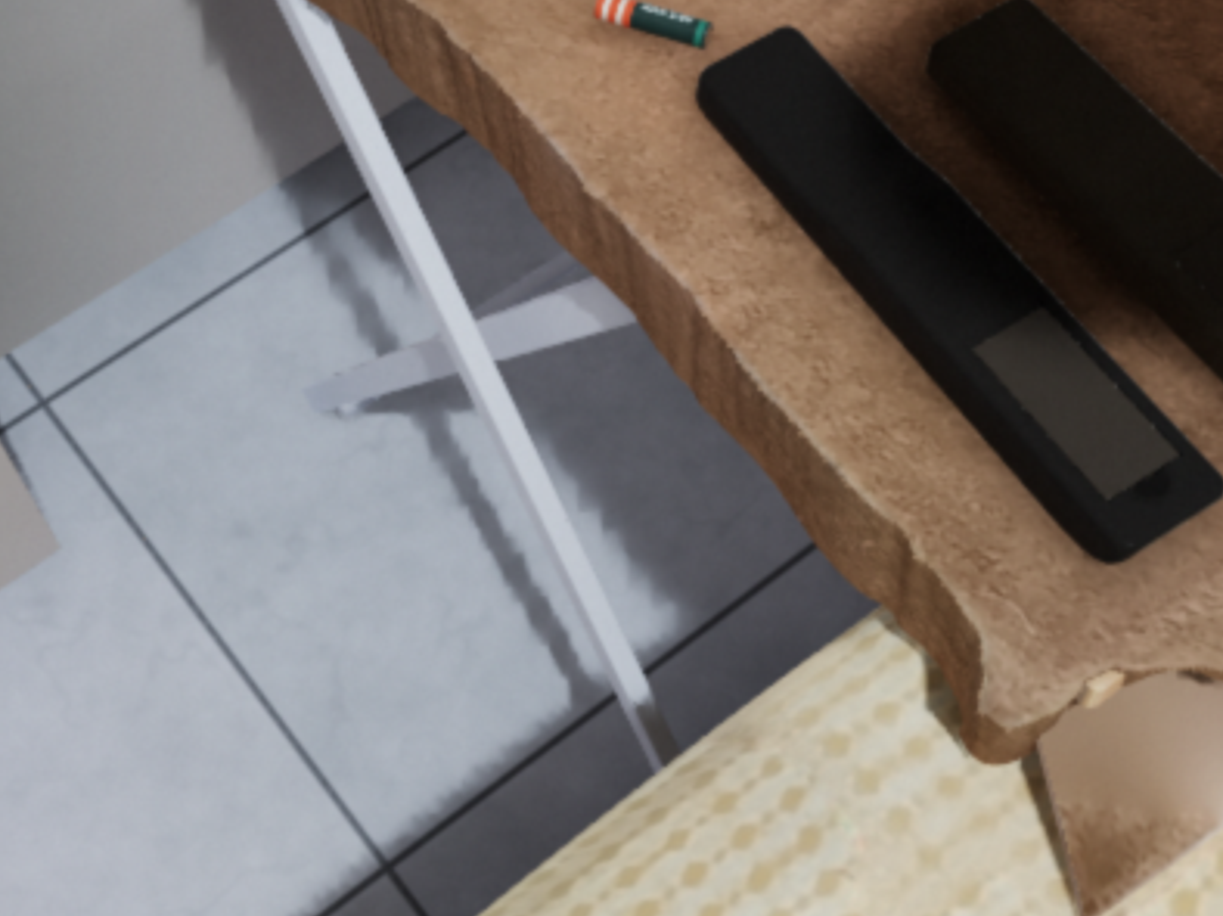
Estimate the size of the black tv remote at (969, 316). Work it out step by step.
Physical size ≈ 22.6 cm
Opposite edges: (728, 56), (1170, 532)
Size in the image = √((1170 - 728)² + (532 - 56)²) = 650 px
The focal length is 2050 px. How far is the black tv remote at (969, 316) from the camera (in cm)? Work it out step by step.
Depth = focal length × physical size / size in the image = 2050 × 22.6 / 650 = 71.3 cm
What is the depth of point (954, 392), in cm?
66.2
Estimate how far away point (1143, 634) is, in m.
0.624
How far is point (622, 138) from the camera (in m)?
0.735
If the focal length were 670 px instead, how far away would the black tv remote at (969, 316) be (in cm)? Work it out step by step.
Depth = focal length × physical size / size in the image = 670 × 22.6 / 650 = 23.3 cm
